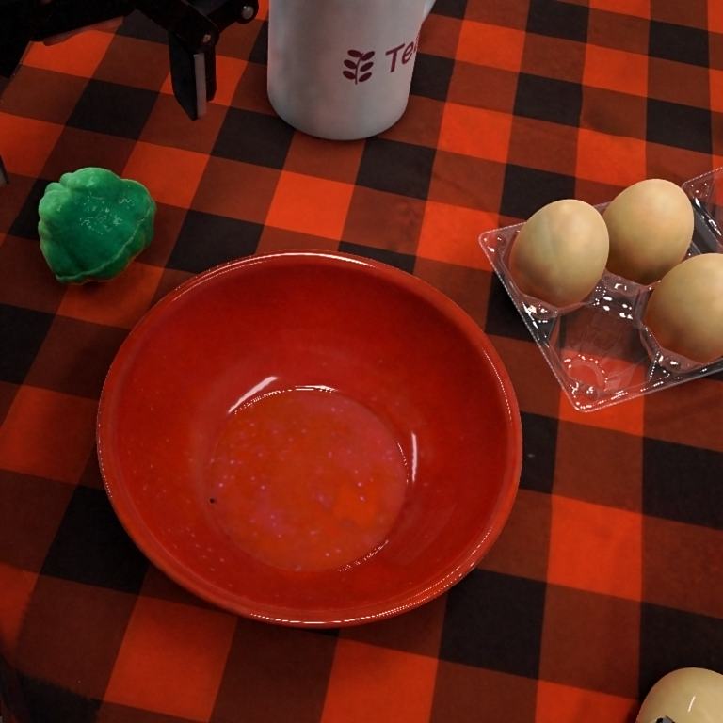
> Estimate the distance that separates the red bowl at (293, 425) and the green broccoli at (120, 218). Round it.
12 centimetres
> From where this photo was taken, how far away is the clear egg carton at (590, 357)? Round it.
44 centimetres
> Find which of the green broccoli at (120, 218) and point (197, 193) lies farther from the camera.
point (197, 193)
